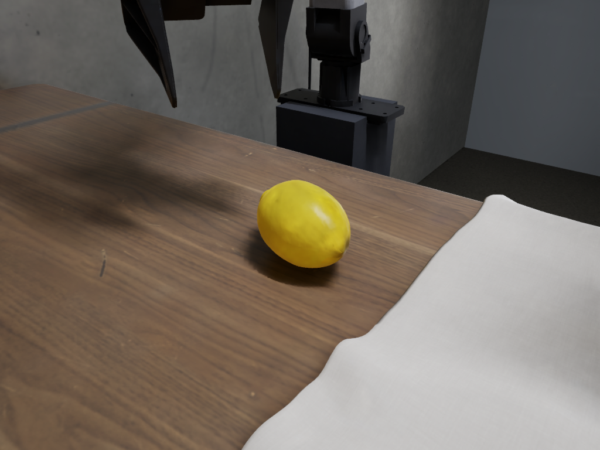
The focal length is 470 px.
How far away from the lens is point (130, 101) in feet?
3.299

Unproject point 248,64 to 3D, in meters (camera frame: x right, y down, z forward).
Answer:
(-0.137, -0.429, 1.258)

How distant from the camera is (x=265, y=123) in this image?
1382 millimetres

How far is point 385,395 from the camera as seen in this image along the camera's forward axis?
233mm

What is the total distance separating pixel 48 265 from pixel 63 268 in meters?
0.013

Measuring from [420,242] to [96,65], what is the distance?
0.803 metres

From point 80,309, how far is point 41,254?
86 millimetres

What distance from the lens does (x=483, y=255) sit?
1.179 ft

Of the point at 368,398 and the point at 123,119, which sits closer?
the point at 368,398

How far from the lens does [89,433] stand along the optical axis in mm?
227

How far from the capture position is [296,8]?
1.347 m

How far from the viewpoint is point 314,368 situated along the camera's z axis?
264 mm

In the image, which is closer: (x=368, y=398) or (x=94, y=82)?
(x=368, y=398)

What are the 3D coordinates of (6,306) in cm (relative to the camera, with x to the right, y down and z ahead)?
(-19.2, 5.3, 30.9)

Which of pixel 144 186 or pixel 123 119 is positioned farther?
pixel 123 119

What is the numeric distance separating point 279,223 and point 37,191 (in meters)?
0.279

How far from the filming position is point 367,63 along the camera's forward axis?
1.759 metres

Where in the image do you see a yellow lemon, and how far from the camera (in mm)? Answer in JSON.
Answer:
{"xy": [323, 228], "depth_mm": 312}
